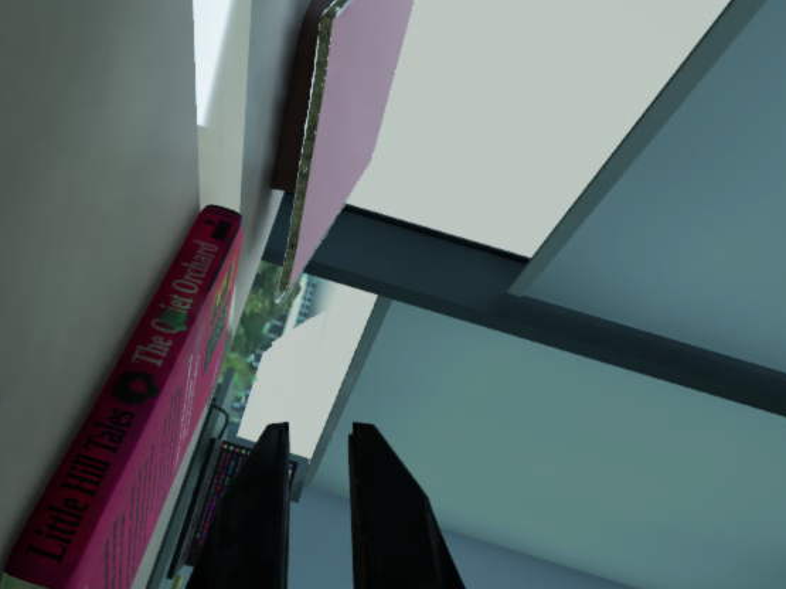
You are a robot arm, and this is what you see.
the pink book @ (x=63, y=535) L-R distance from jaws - 3.7 in to the left
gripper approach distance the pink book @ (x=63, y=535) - 2.5 in
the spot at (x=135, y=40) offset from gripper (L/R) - 2.3 in to the left
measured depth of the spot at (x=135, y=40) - 9.6 in
